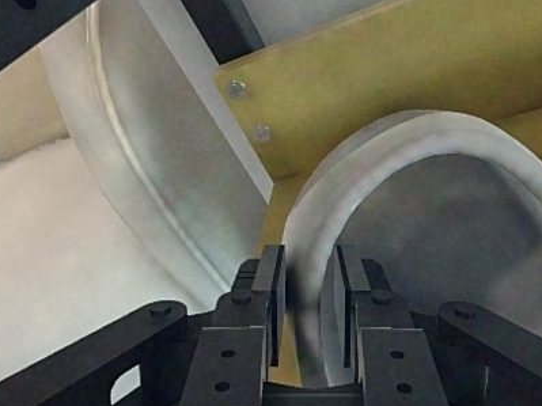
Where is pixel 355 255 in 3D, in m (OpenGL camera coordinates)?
(0.026, -0.015, -0.144)

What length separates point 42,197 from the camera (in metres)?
0.579

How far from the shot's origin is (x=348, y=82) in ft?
0.810

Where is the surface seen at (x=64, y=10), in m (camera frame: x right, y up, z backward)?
(-0.063, 0.060, -0.145)

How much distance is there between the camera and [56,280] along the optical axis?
0.466 meters

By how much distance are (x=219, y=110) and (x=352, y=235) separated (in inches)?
6.90

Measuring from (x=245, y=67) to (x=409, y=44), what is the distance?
8.7 centimetres

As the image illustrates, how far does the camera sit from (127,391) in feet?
1.676

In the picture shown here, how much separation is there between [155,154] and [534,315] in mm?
330

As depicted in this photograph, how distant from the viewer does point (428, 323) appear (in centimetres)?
11.2

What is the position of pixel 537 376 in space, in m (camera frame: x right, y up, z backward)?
(0.048, -0.031, -0.085)

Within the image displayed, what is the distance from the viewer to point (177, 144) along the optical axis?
45.1 centimetres

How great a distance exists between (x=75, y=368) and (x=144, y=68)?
1.360 ft

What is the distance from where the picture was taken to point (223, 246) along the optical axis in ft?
1.482

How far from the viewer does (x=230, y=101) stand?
269mm

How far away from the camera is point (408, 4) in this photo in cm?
21.5
